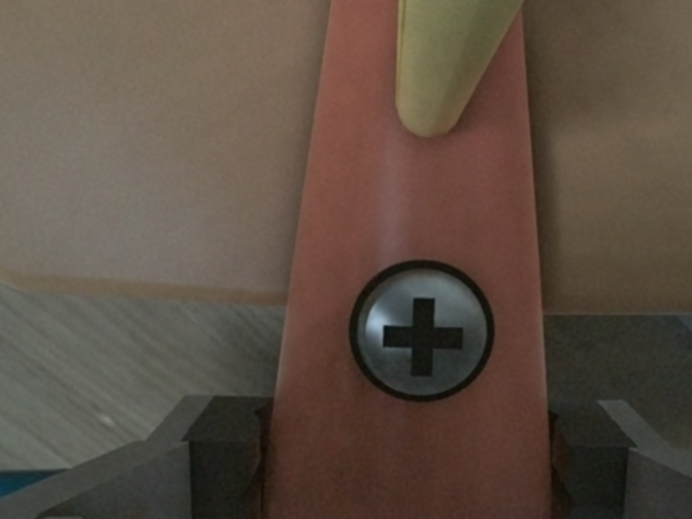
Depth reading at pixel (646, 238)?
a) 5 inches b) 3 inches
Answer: b
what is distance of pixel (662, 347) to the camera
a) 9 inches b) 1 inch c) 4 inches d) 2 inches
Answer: a
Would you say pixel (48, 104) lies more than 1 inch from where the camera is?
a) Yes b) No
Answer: a
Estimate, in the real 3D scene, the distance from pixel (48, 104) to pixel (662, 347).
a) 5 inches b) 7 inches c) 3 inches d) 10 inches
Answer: d
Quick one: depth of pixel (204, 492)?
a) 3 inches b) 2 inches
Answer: a
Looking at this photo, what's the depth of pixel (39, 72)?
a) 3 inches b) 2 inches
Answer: a
